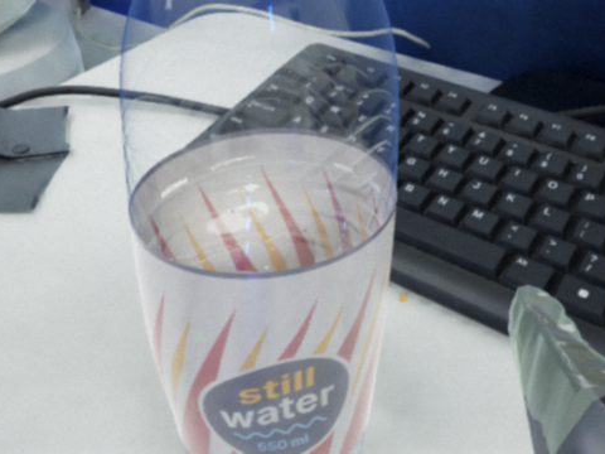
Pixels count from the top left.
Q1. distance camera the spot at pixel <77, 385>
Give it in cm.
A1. Maybe 27.7 cm.

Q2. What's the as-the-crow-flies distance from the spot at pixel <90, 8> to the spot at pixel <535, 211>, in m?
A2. Close to 0.594 m.

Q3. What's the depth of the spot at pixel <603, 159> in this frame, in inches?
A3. Maybe 13.7 in.

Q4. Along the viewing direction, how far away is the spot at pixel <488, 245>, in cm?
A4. Around 31.0 cm.

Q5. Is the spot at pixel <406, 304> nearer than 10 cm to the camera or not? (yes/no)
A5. no

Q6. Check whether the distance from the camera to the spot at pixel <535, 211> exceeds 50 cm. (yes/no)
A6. no

